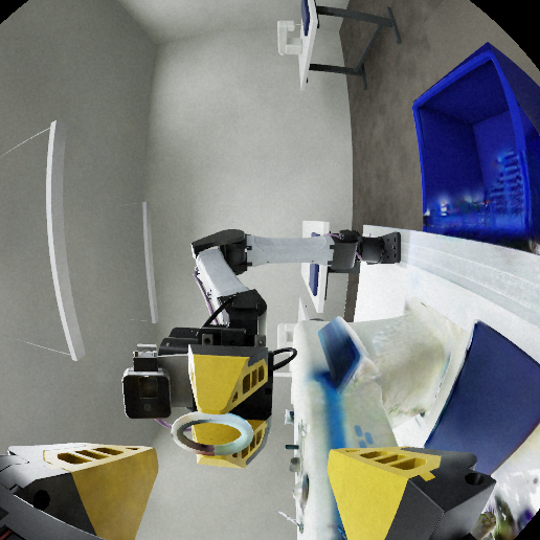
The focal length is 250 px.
Which way is the spot at pixel (x=259, y=339), left or right of the gripper jaws?

I'd say right.

Give me the in-plane correction for aiming the gripper at the spot at pixel (x=151, y=383).

8 centimeters left and 1 centimeter up to line up with the spot at pixel (x=151, y=383).

Operator check: the spot at pixel (x=367, y=435) left or right of TCP?

For the spot at pixel (x=367, y=435), it's right.

